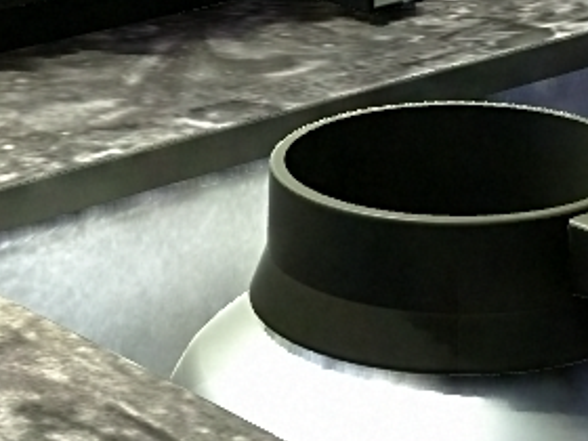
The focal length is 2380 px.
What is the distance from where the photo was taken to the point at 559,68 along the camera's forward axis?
806mm

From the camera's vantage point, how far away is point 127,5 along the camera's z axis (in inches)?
32.37

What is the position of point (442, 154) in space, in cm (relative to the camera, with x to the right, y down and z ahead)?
(4.2, -1.9, 67.8)

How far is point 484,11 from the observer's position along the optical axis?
0.837 m

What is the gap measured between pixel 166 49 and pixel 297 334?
0.212 meters

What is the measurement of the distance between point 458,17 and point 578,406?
264 mm

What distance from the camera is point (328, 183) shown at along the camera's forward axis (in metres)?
0.665

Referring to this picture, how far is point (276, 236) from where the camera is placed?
2.038 ft

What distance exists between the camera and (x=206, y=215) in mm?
720

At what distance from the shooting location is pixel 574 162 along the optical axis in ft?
2.173

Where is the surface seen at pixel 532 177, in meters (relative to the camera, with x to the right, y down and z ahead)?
(0.067, -0.012, 0.673)

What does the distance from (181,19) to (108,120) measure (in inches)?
4.57

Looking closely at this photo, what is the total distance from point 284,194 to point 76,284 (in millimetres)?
105

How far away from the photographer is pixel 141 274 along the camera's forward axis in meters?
0.708

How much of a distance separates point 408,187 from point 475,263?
0.097m

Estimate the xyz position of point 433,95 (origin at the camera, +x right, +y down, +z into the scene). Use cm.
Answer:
(4.5, -4.0, 77.0)

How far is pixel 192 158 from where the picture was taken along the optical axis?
71.1 cm
